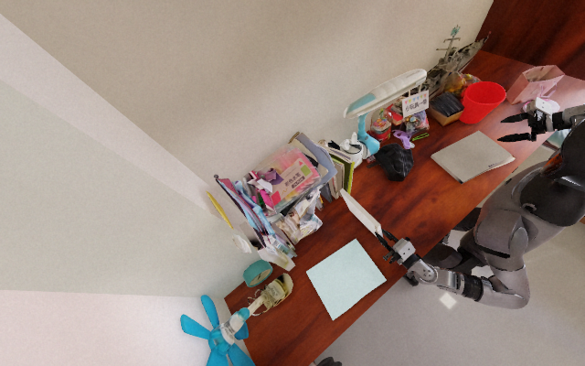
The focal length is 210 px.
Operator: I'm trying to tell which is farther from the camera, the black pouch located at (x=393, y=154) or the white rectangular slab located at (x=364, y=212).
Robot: black pouch
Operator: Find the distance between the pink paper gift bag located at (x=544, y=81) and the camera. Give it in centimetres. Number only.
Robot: 86.3
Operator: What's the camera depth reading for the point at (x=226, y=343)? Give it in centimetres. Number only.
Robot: 61.3
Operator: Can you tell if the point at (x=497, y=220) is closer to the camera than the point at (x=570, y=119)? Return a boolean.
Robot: True
